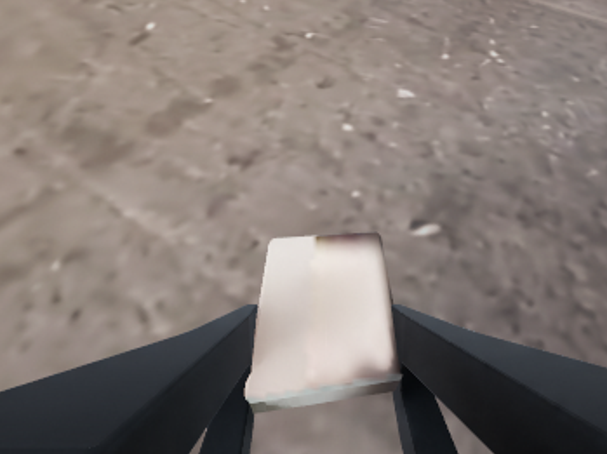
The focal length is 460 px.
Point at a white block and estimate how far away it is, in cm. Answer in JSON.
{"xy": [345, 352], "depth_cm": 9.5}
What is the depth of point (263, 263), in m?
0.169
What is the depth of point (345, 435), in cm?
13.2
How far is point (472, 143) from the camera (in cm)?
20.6
